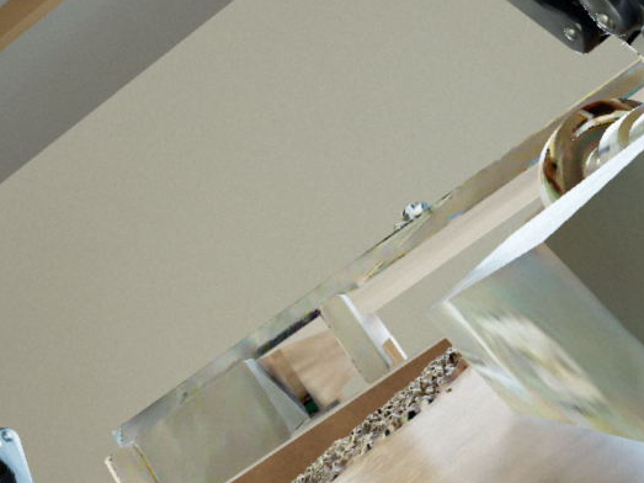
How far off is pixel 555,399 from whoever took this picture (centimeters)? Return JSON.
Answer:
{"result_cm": 11.6}
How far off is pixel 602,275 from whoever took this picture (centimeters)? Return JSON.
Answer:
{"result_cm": 7.0}
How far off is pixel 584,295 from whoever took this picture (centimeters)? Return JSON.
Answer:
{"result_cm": 7.2}
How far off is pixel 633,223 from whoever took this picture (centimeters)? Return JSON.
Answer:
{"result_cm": 7.1}
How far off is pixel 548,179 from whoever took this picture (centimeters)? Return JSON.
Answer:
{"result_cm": 47.7}
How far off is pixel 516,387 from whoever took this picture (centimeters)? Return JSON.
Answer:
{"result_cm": 13.7}
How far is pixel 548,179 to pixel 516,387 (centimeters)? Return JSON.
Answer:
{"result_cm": 37.4}
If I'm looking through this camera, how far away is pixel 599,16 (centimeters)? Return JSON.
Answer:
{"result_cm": 14.6}
